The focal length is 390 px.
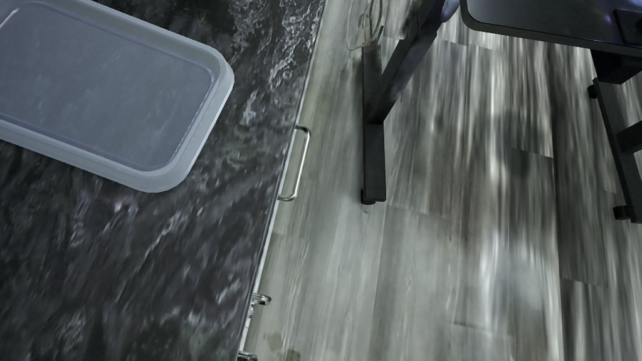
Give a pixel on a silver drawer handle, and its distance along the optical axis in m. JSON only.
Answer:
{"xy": [296, 181], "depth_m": 0.483}

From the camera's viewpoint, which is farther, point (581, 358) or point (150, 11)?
point (581, 358)

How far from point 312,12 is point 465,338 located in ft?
3.640

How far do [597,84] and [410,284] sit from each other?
1151 millimetres

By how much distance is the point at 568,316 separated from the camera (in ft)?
4.138

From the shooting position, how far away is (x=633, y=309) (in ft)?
4.290

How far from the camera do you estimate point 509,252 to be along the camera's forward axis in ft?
4.298

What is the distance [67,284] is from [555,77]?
73.35 inches

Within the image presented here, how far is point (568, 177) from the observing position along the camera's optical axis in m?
1.460

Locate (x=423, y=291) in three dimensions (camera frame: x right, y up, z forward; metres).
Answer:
(0.322, -0.348, 1.214)

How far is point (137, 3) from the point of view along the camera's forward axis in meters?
0.386

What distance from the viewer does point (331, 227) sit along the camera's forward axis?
1241 millimetres

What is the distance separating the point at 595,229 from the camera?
1.397m

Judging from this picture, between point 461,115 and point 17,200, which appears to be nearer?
point 17,200

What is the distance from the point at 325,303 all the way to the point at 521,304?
0.644m

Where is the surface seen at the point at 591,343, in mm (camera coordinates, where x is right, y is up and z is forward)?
(869, -524, 1241)

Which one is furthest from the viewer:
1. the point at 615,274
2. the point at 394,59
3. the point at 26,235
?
the point at 615,274

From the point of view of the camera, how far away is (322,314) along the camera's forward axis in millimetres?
1141
